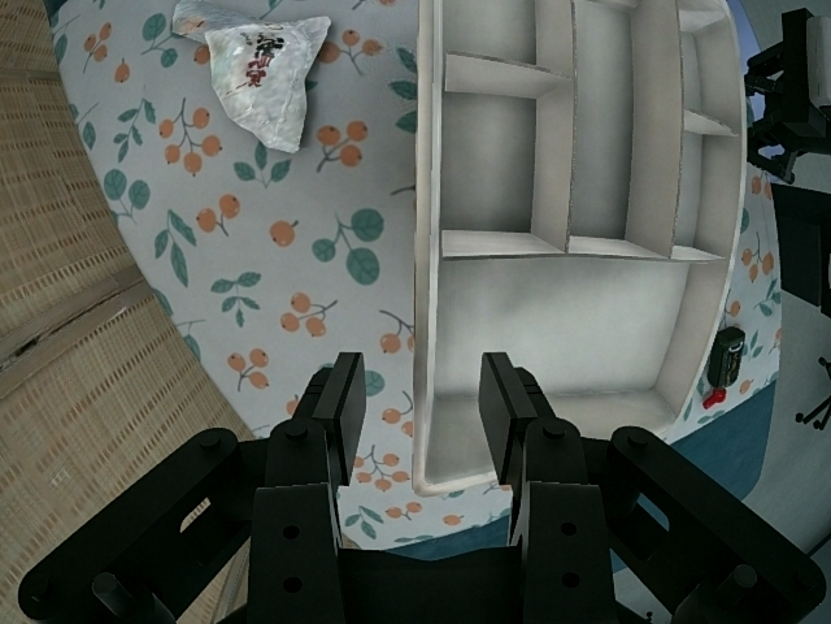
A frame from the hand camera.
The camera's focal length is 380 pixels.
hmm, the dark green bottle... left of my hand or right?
right
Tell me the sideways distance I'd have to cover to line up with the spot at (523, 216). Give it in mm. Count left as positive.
-41
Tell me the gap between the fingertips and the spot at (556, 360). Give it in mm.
84
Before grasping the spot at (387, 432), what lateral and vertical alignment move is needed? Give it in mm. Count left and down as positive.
+34, +212
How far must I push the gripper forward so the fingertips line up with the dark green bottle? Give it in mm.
215
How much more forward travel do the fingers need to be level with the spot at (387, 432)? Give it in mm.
244
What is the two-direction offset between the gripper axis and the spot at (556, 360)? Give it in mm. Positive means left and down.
-64, +19
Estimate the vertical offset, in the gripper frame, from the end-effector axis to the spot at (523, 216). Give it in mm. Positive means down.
-47
